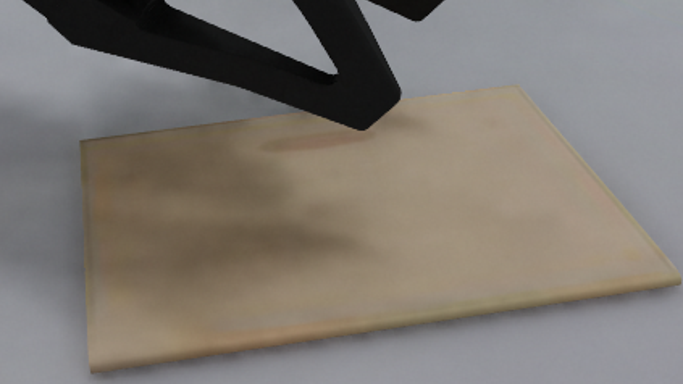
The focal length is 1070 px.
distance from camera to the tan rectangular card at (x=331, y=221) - 0.285m
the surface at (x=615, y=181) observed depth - 0.305m
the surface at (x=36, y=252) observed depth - 0.280m
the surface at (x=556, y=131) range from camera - 0.324m
